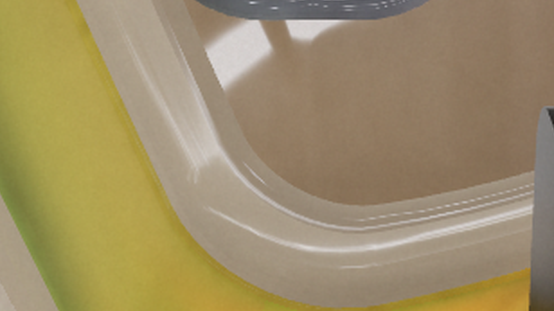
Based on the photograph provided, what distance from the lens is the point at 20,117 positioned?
143mm

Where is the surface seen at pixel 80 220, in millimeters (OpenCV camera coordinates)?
(-23, 8, 150)

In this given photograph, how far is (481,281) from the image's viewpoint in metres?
0.178

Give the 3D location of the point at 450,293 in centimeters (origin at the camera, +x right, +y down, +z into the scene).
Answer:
(2.5, 2.0, 17.9)

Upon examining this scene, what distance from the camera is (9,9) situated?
0.484 feet

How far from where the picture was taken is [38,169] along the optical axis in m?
0.144

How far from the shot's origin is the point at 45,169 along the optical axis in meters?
0.146

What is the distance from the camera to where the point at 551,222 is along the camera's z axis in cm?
6.7

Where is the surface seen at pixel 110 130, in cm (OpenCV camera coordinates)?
(-2.2, -0.3, 16.5)

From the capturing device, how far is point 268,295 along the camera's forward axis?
0.180 meters

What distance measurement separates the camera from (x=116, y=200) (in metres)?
0.161

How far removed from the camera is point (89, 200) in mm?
154
